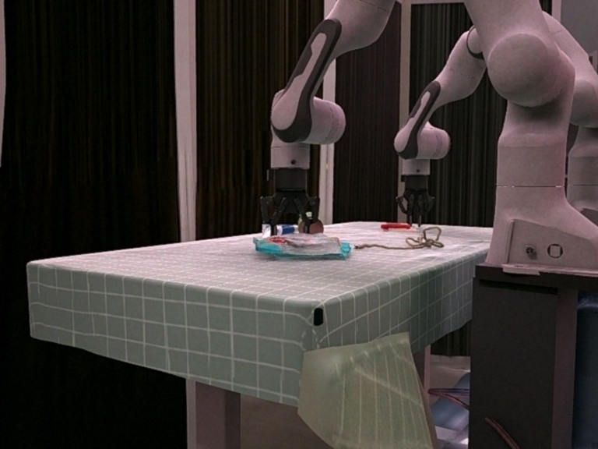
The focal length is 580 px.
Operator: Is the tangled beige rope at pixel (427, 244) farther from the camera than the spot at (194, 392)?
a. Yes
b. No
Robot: b
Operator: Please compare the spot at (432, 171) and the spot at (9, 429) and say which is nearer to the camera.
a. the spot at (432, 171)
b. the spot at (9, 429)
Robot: b
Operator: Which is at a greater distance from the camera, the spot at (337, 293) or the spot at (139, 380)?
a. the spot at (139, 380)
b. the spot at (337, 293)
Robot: a
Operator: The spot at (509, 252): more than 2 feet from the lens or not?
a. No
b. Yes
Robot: b
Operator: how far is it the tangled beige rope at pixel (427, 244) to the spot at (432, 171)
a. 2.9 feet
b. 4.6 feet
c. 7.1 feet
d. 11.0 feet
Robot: b
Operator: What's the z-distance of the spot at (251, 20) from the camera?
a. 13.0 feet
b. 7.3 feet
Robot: b
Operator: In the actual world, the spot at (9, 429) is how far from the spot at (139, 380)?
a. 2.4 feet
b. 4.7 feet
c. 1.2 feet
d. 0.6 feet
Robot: c
